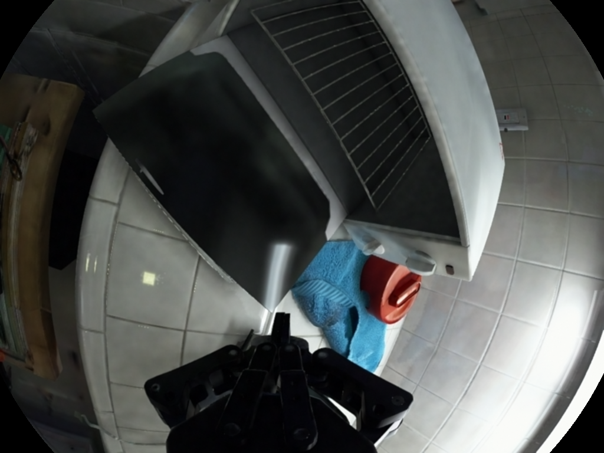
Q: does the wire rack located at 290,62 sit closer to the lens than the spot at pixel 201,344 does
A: Yes
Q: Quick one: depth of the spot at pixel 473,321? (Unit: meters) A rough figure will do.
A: Around 0.36 meters
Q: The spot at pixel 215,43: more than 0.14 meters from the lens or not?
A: Yes
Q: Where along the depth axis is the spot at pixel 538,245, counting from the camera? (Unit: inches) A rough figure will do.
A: Around 11 inches
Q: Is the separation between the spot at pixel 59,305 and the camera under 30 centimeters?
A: No
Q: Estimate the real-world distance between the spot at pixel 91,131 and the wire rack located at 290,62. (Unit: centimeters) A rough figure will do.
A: Around 117 centimeters
